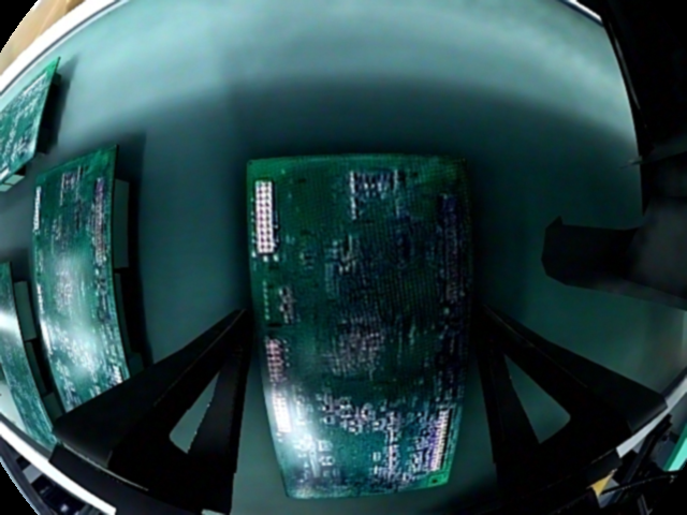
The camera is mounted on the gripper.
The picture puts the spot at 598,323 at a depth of 5.0 inches.
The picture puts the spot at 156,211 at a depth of 4.4 inches.
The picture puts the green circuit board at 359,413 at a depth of 4.0 inches.
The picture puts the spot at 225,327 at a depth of 3.3 inches.
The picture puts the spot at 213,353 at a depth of 2.8 inches.
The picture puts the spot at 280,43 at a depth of 4.4 inches.
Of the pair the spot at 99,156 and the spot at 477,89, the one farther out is the spot at 477,89.
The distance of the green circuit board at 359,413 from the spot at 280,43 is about 7.1 inches.
